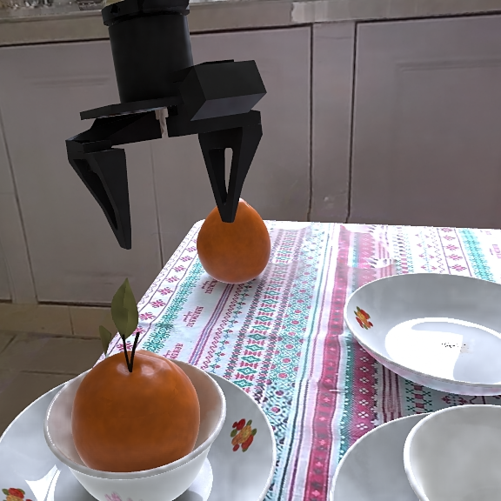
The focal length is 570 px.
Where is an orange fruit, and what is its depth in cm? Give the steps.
Position in the image: (216, 251)
Edges: (198, 255), (267, 231)
Size in pixels = sqrt((267 - 198)**2 + (255 - 231)**2) = 73 px
Physical size ~ 7.8 cm
Distance = focal length * physical size / size in pixels = 570 * 7.8 / 73 = 60.9 cm
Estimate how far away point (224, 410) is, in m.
0.34
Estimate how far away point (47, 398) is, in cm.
41.0
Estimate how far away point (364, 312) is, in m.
0.52
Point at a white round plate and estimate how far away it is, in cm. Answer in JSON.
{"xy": [419, 333], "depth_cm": 50.7}
